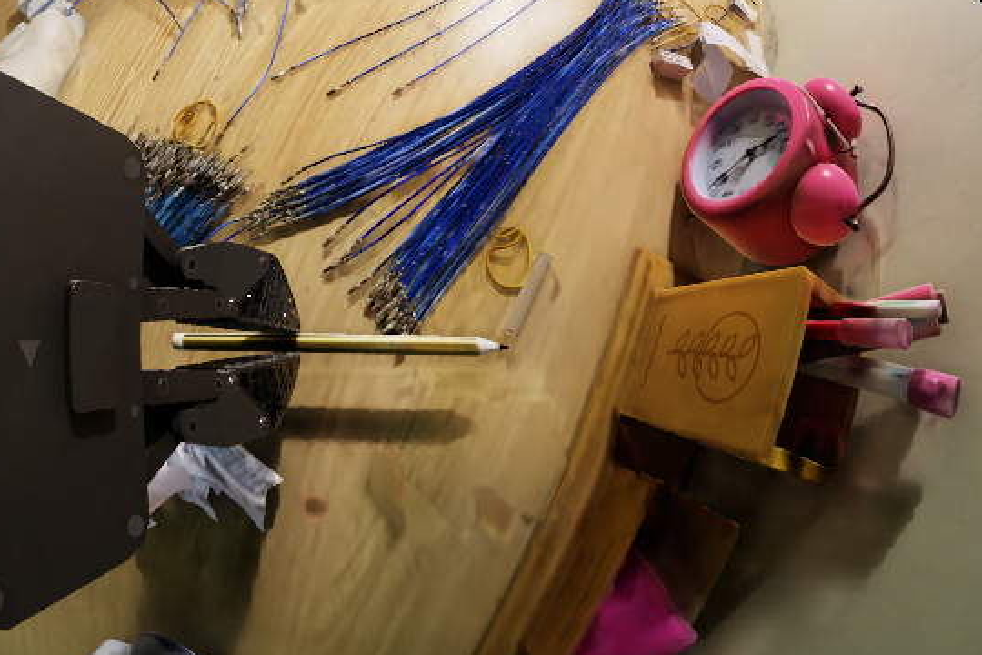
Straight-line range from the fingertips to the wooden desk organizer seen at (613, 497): 18.2 centimeters.
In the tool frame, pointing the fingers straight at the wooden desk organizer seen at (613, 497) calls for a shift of 15.9 centimeters right and 8.2 centimeters down.
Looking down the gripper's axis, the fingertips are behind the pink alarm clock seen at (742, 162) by 1.4 centimeters.
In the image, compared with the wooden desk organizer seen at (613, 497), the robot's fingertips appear higher.
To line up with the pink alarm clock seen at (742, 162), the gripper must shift right.
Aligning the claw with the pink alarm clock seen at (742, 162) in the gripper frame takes 23.3 centimeters right and 9.9 centimeters up.
